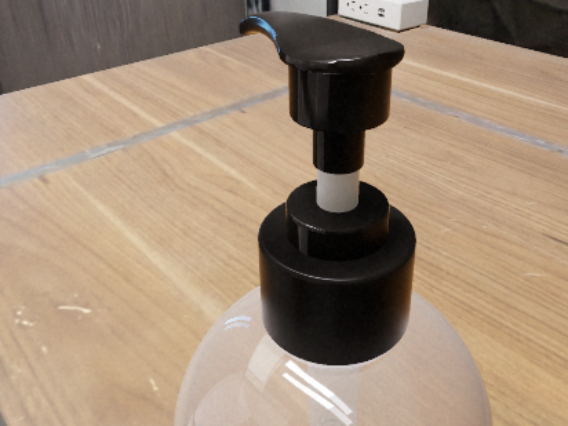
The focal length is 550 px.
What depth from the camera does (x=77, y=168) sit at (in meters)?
0.507

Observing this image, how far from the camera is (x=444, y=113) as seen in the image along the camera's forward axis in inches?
22.64

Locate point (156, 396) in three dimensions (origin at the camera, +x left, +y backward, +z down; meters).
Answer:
(0.063, -0.309, 0.089)

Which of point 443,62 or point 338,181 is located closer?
point 338,181

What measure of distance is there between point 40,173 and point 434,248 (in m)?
0.344

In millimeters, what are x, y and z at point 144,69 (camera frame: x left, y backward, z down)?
(181, -719, -195)

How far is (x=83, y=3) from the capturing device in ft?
5.848

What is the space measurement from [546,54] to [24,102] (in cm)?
67.8

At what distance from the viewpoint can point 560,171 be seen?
469 millimetres

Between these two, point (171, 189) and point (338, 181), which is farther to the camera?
point (171, 189)

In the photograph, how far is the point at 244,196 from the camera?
1.504 feet

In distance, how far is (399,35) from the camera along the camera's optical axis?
820 mm

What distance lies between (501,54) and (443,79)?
0.141m

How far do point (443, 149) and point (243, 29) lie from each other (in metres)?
0.432

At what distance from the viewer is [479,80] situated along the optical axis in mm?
652

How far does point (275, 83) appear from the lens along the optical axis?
66.5 centimetres
